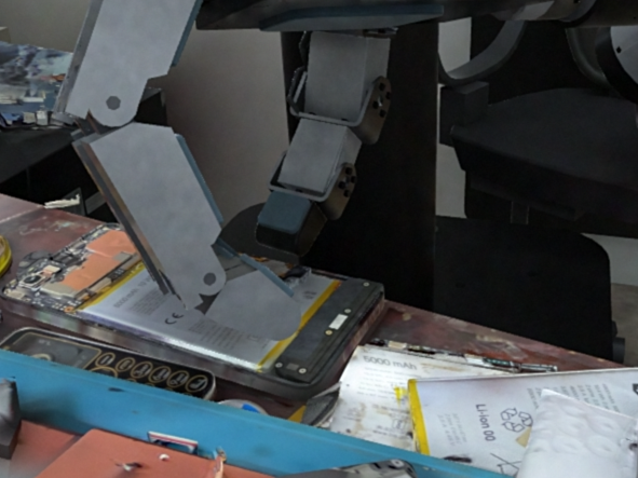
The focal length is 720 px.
The z-distance from the camera to the surface at column 592, row 195 is one hundred one centimetres.
Looking at the surface at column 303, row 327 and the surface at column 613, row 445, the one further back is the surface at column 303, row 327.
The surface at column 588, row 44 is at a depth of one hundred twenty-six centimetres.
The surface at column 146, row 236 sits twenty-one centimetres from the camera.
The camera is separated from the surface at column 158, row 17 by twenty centimetres.
From where the picture was taken, the surface at column 342, row 456 is about twenty-two centimetres away.
